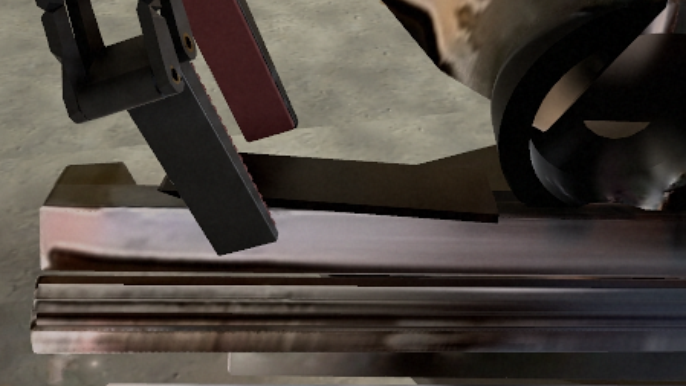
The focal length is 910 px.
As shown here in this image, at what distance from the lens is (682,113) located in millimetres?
346

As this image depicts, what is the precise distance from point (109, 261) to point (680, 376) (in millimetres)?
224

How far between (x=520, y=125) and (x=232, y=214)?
0.344 feet

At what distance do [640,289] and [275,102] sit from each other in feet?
0.510

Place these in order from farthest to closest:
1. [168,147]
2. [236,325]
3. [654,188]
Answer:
1. [654,188]
2. [236,325]
3. [168,147]

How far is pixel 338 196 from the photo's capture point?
33.1cm

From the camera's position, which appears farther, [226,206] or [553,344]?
[553,344]

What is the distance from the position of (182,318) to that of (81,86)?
0.299 feet

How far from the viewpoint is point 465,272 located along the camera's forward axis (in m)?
0.338

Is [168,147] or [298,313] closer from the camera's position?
[168,147]

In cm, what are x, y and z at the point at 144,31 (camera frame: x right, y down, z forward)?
(-5.5, -4.4, 24.8)

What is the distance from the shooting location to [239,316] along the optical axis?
311 millimetres

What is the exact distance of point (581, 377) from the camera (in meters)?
0.362

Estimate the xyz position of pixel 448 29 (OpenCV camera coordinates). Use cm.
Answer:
(4.0, -6.2, 34.7)

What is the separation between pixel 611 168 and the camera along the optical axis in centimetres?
36.1

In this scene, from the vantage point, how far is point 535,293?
13.14 inches

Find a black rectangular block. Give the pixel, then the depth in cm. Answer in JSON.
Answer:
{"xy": [401, 185], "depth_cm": 34.5}

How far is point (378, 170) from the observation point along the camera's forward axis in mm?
358
